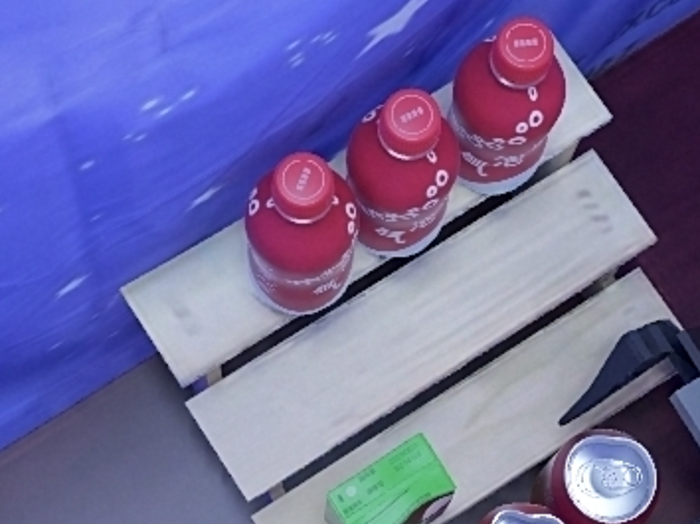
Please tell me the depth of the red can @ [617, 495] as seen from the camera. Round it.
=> 103 centimeters
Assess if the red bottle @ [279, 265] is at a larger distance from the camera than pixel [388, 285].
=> No
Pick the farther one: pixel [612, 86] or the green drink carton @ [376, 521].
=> Pixel [612, 86]
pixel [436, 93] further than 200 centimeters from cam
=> No
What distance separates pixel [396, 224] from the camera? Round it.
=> 92 centimeters
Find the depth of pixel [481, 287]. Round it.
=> 106 centimeters
